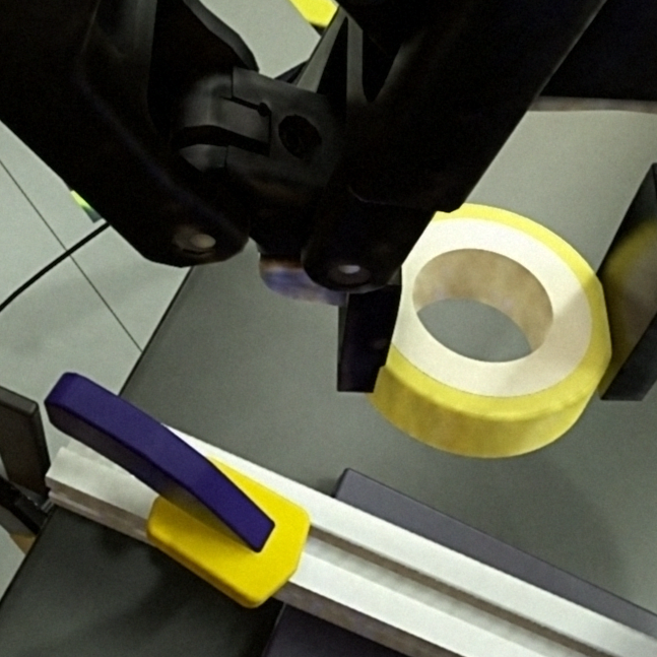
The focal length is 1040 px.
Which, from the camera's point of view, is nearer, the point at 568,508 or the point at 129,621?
the point at 129,621

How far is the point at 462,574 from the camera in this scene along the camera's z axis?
272mm

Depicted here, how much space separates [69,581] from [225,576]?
0.207 feet

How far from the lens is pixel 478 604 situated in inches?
10.87

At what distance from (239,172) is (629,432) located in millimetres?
257

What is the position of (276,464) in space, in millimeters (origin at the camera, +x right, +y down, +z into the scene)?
(-16, 42, 318)

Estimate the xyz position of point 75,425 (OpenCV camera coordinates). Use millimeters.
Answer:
(-58, 22, 239)

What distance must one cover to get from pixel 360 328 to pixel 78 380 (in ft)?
0.35

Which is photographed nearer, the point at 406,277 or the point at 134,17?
the point at 134,17

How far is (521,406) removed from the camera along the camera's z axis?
0.508 feet

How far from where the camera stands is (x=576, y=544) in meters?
0.33

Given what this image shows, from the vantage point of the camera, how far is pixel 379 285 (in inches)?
5.03

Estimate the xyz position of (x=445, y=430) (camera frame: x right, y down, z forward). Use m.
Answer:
(0.018, 0.016, 0.160)

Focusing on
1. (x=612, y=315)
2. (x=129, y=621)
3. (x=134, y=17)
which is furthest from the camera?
(x=129, y=621)

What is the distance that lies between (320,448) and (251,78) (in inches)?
8.17

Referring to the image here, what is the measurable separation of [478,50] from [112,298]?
1.17 meters

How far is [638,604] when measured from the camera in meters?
0.32

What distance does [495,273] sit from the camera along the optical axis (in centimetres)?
17.4

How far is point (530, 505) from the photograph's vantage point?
1.077 feet

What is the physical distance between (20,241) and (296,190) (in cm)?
116.5

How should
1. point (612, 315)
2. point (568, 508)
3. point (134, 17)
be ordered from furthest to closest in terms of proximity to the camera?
1. point (568, 508)
2. point (612, 315)
3. point (134, 17)

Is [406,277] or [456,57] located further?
[406,277]

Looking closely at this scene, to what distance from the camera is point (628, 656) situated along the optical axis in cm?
27.1
